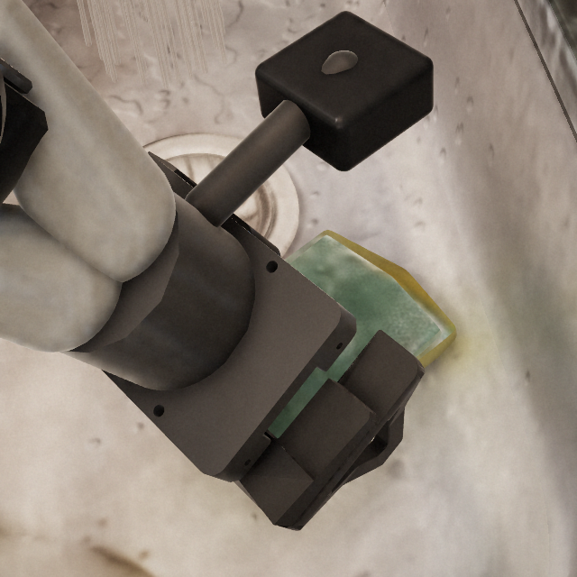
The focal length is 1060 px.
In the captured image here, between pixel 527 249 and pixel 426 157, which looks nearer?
pixel 527 249

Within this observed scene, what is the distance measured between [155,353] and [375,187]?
0.22 m

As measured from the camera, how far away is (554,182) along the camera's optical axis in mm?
357

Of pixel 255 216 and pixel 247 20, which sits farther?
pixel 247 20

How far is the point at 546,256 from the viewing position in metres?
0.37

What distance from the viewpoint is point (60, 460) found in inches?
17.25

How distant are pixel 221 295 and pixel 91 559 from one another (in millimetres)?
155

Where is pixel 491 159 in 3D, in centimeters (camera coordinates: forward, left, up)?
(41.2, -7.9, 5.0)

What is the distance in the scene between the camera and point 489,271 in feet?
1.40

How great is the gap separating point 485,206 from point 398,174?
8.0 cm

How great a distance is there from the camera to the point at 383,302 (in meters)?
0.43

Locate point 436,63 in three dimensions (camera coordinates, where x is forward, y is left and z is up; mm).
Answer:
(467, -65, 99)

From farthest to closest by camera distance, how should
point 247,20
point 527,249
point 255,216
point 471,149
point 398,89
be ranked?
point 247,20 > point 255,216 > point 471,149 > point 527,249 > point 398,89

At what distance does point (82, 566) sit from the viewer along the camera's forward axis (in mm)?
410

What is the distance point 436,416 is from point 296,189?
14.3 centimetres

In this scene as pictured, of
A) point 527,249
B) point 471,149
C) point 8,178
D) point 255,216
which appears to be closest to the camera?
point 8,178

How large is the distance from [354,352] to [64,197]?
0.17 metres

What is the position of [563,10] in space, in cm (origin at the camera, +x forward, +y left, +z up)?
(34.2, -8.9, 9.0)

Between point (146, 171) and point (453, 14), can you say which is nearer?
point (146, 171)

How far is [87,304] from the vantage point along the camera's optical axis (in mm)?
282

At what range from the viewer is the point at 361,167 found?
0.51m

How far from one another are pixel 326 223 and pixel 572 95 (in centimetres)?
18.1

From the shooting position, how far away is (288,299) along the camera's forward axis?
1.060ft
